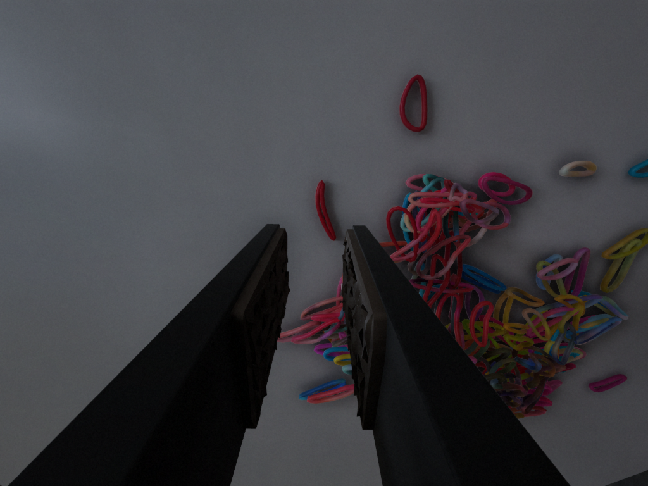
* **nearer of point x=210, y=442 and the magenta rubber band at x=600, y=389:** point x=210, y=442
* **depth of the red rubber band at x=320, y=185:** 0.10 meters
* **closer one (point x=426, y=221, point x=277, y=266):** point x=277, y=266
